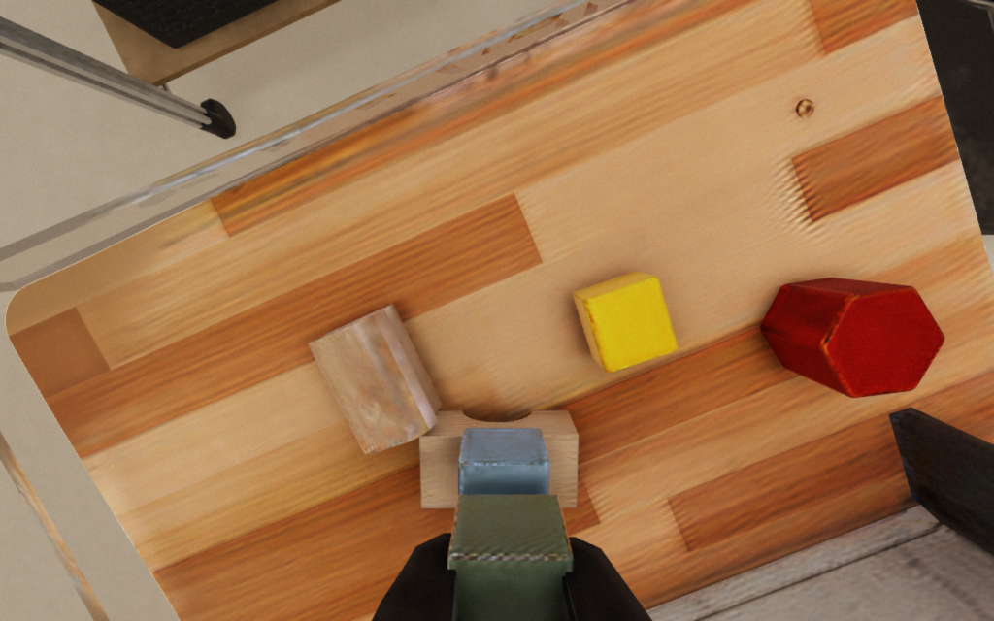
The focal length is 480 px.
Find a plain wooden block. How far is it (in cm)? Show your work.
Location: (379, 399)
Edges: (349, 323), (408, 441)
Span in the image = sqrt((408 - 349)^2 + (441 - 323)^2) = 132 px
Real span: about 4.9 cm
Depth = focal length * real span / span in the image = 480 * 4.9 / 132 = 17.8 cm
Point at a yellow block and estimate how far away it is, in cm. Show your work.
Location: (635, 331)
Edges: (585, 334), (666, 307)
Span in the image = sqrt((666 - 585)^2 + (334 - 307)^2) = 85 px
Real span: about 3.4 cm
Depth = focal length * real span / span in the image = 480 * 3.4 / 85 = 19.2 cm
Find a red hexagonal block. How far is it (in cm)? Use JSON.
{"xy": [832, 349], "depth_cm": 16.6}
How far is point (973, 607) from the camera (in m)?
0.171
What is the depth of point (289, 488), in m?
0.217
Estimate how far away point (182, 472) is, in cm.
21.6
